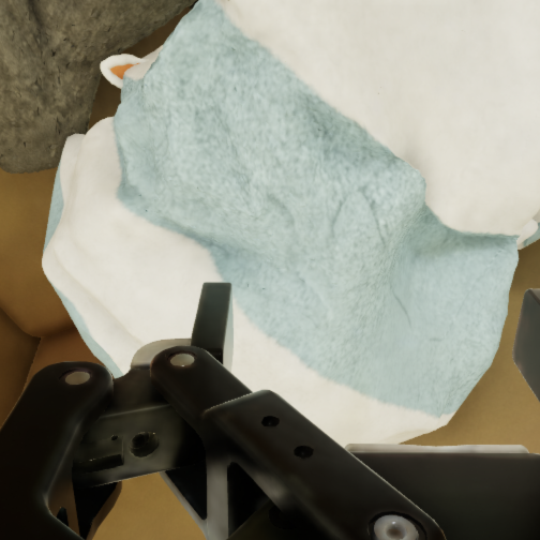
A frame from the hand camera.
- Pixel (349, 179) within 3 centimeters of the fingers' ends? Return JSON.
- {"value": false}
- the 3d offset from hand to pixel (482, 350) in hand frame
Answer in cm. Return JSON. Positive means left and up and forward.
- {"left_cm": -7.7, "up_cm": -8.4, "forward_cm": 11.4}
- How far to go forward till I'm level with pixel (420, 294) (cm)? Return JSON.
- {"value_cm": 11.4}
